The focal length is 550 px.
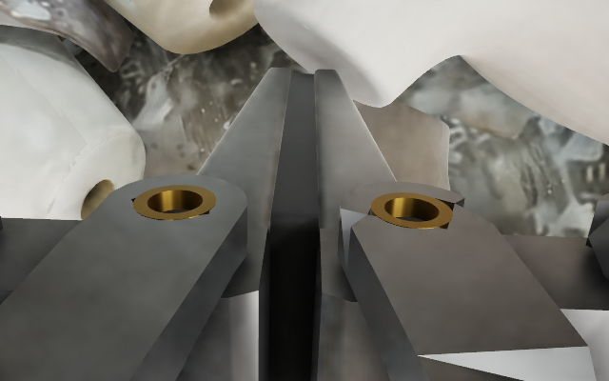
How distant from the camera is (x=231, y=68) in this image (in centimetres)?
21.2

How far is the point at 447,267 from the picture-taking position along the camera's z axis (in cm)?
3.4

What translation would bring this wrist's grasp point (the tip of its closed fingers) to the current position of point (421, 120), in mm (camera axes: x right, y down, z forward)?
(33, -6, 44)

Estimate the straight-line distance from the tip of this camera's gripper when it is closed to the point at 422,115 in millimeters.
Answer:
57

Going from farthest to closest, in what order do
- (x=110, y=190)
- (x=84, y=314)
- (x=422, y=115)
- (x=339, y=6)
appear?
(x=110, y=190) → (x=422, y=115) → (x=339, y=6) → (x=84, y=314)

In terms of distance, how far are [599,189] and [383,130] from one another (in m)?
0.086

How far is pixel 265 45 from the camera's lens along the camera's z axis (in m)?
0.210

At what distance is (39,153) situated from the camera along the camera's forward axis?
0.490 feet

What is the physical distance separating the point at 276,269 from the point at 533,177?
158 mm

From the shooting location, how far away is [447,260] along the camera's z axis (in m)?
0.034

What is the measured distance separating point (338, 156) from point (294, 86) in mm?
37

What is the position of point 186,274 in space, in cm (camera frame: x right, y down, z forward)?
(-0.7, 0.5, 3.2)

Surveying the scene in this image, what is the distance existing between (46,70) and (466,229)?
15.5 cm

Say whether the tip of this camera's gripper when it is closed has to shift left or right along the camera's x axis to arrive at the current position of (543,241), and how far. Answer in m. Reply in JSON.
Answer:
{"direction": "right", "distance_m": 0.021}

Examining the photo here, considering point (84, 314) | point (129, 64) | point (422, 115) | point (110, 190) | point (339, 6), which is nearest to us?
point (84, 314)

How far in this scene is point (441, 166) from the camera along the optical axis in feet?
0.506

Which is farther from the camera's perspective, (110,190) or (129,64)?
(129,64)

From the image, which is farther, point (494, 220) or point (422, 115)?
point (494, 220)

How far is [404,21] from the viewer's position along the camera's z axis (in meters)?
0.099

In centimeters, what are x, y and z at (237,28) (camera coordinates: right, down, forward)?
(-2.2, -5.4, 18.3)

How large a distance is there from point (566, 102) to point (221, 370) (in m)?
0.117

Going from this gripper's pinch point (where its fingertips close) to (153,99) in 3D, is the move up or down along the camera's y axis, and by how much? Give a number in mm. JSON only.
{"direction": "up", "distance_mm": 22}

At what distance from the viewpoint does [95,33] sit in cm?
17.5

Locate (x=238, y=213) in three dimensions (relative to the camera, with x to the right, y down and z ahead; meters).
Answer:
(-0.005, 0.002, 0.039)

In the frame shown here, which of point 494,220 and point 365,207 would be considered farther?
point 494,220

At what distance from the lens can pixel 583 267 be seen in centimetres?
4.3

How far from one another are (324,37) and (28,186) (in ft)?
0.314
